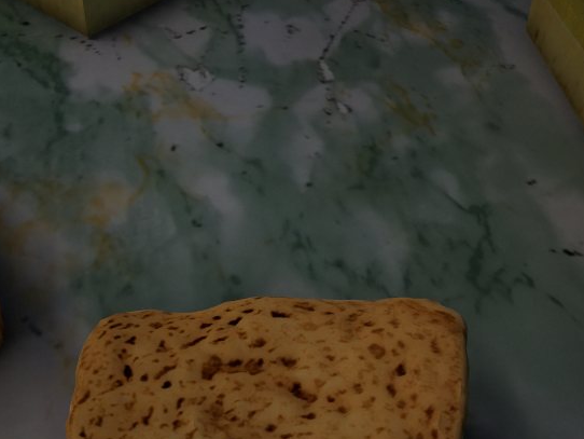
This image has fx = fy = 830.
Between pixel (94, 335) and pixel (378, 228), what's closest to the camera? Pixel (94, 335).
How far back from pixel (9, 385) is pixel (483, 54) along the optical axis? Roughly 85 mm.
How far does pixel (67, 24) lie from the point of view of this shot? Roughly 244 mm.
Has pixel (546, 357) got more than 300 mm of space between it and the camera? No.
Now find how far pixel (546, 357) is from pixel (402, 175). Roughly 59 mm.
